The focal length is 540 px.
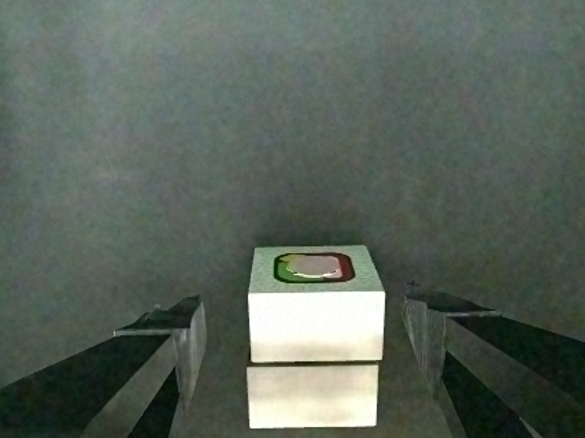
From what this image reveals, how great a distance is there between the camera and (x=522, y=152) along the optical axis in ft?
0.552

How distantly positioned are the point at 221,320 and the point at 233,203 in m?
0.042

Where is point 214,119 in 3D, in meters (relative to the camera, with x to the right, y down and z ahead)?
(-0.024, -0.030, 0.165)

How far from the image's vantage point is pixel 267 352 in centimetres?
14.6

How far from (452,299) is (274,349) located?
50 mm

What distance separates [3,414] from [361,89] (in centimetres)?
12.5

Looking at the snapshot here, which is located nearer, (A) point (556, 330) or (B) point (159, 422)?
(B) point (159, 422)

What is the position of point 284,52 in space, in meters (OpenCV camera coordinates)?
(-0.002, -0.048, 0.159)

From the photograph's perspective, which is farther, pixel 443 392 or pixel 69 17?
pixel 69 17

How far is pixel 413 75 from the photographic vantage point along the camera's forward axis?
161mm

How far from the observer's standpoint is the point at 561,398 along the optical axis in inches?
3.00

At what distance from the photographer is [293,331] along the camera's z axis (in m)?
0.144

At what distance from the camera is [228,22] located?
0.514 feet

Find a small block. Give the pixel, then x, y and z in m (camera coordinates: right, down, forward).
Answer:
(291,318), at (0.000, 0.027, 0.143)

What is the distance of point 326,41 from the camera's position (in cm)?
15.8

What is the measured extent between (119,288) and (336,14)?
0.362ft

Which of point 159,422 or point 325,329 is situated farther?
point 325,329

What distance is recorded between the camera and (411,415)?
0.646ft
